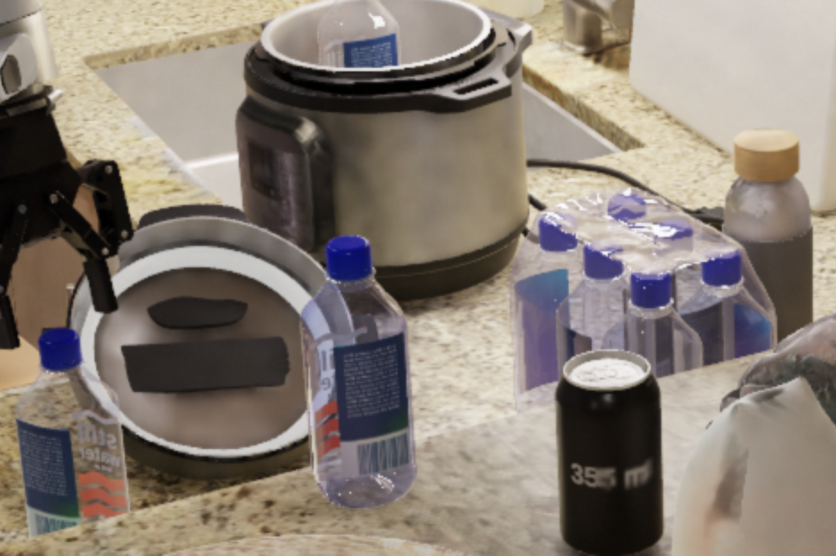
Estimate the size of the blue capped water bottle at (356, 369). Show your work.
Actual size ≈ 15.4 cm
Opposite edges: (350, 281), (367, 507)
Size in pixels = sqrt((367 - 350)^2 + (507 - 281)^2) = 227 px
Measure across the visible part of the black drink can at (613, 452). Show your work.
Actual size ≈ 6.5 cm
Opposite edges: (557, 454), (661, 451)
Size in pixels = sqrt((661 - 557)^2 + (454 - 451)^2) = 104 px
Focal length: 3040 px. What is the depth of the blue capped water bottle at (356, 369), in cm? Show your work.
Depth = focal length * actual size / size in pixels = 3040 * 15.4 / 227 = 206.2 cm
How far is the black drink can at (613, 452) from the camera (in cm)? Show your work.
Depth = focal length * actual size / size in pixels = 3040 * 6.5 / 104 = 190.0 cm
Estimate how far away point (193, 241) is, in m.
2.426
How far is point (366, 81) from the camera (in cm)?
249.4
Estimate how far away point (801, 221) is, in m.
2.269
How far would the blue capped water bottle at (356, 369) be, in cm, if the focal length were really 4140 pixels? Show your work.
Depth = focal length * actual size / size in pixels = 4140 * 15.4 / 227 = 280.9 cm
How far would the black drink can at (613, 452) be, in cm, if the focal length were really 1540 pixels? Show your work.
Depth = focal length * actual size / size in pixels = 1540 * 6.5 / 104 = 96.2 cm
